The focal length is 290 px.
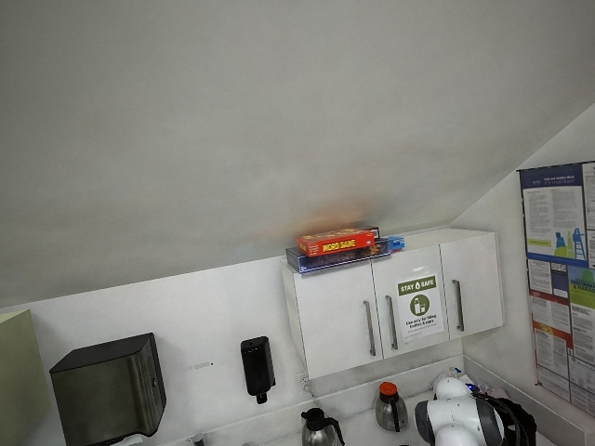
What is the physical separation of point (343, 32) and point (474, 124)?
23.02 inches

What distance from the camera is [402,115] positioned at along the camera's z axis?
0.79 metres

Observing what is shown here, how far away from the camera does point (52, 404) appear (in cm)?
129.9

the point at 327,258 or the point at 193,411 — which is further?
the point at 193,411

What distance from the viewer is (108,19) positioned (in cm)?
44.6

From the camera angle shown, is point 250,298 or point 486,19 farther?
point 250,298

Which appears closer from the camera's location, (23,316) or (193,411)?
(23,316)

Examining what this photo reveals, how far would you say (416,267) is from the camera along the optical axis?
130.0 cm

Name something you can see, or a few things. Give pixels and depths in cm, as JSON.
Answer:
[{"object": "red game box", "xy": [318, 248], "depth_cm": 110.8}, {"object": "steel container", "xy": [314, 430], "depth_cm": 138.0}, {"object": "steel pot", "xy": [394, 408], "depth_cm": 141.4}, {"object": "white cabinet", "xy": [418, 269], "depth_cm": 130.2}]

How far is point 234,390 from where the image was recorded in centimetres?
147.4

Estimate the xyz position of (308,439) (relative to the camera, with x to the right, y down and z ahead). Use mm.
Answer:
(50, 1025, 1376)

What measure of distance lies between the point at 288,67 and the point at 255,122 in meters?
0.15

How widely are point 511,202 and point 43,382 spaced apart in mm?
2212

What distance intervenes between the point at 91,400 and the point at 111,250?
615mm

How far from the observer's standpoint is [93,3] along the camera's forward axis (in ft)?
1.40

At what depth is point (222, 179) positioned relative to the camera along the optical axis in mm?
848

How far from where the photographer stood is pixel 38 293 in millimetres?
1201

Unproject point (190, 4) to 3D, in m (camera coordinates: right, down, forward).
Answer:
(-0.168, -0.342, 0.455)
